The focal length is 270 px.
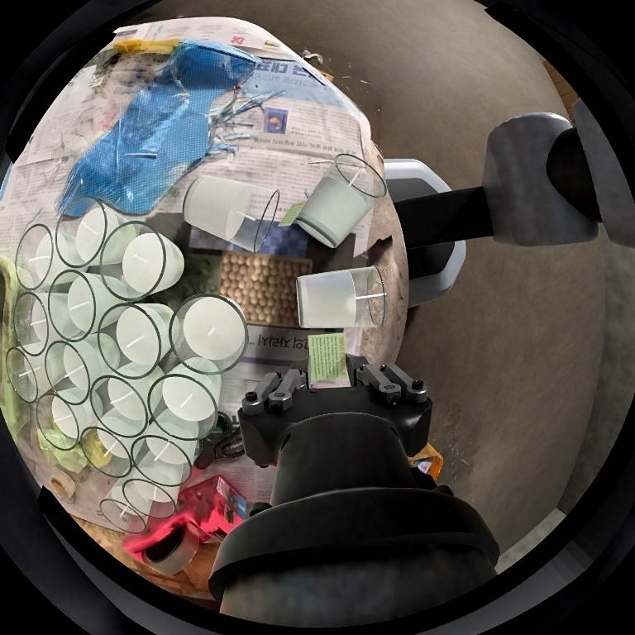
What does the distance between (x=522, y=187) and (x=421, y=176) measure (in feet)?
1.910

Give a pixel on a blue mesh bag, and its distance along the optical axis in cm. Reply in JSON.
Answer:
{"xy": [154, 123], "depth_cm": 23.3}

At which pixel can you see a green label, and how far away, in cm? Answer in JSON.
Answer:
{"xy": [329, 361], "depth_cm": 23.1}

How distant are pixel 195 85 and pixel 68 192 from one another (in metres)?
0.218

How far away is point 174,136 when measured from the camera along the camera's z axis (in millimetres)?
244

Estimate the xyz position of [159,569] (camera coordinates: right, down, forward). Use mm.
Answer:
(-203, 322, 191)

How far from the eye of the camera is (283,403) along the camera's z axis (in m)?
0.116

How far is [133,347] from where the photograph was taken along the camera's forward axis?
225mm

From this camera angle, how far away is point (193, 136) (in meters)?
0.250

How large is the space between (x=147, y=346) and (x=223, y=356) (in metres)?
0.080

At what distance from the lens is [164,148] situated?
0.802 feet

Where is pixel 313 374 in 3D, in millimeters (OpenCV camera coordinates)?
(-3, 50, 234)

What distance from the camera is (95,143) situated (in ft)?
0.698

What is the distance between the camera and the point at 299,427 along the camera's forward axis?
90 millimetres

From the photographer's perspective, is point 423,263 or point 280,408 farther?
point 423,263

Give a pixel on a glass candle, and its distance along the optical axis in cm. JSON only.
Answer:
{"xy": [350, 180], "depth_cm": 23.6}

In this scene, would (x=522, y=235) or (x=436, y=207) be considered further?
(x=436, y=207)

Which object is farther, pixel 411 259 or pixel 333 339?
pixel 411 259

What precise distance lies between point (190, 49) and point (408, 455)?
0.507 m

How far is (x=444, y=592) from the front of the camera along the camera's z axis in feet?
0.067
